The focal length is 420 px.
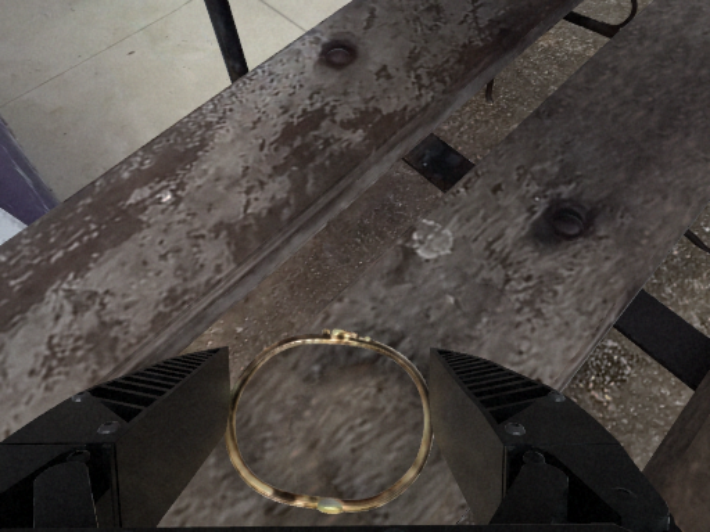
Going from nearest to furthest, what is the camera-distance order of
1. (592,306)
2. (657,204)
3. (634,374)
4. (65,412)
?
(65,412), (592,306), (657,204), (634,374)

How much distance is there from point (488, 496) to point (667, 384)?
2.224 feet

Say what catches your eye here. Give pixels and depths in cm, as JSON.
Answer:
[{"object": "gold bangle", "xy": [372, 503], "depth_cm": 12.9}]

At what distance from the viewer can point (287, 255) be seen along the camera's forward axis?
0.22 metres

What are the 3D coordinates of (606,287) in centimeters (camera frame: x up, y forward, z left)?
(-1.0, 18.9, -11.3)

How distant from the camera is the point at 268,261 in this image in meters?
0.21

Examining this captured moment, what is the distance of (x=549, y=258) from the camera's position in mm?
195

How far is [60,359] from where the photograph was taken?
18.1 centimetres

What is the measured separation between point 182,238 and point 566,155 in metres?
0.20

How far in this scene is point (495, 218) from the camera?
0.20m

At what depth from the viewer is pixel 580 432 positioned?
0.271 ft

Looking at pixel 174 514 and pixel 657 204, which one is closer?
pixel 174 514

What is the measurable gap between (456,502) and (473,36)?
0.25 m

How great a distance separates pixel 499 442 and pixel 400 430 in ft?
0.30

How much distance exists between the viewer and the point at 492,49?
0.25 m

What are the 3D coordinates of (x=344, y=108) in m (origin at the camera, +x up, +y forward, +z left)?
(0.088, 0.235, 0.006)

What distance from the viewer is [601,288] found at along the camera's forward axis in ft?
0.62

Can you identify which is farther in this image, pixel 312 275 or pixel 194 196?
pixel 312 275
